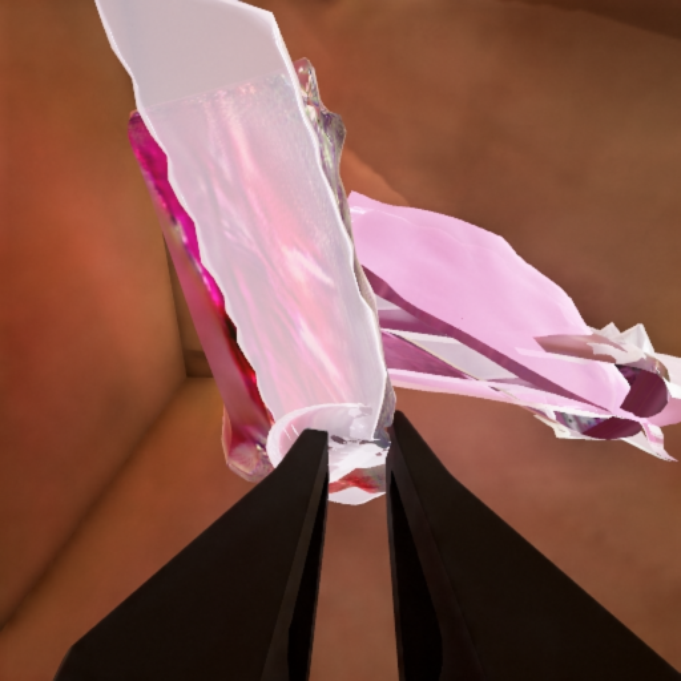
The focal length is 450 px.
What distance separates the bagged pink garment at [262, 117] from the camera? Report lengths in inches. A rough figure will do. 3 in.
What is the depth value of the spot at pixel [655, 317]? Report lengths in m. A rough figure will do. 0.24 m.
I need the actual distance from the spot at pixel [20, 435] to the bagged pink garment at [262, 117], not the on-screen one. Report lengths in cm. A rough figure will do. 15 cm.
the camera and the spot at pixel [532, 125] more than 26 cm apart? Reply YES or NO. NO.
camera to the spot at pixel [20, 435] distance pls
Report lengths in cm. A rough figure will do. 16 cm.
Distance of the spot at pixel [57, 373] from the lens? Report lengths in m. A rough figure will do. 0.17 m.
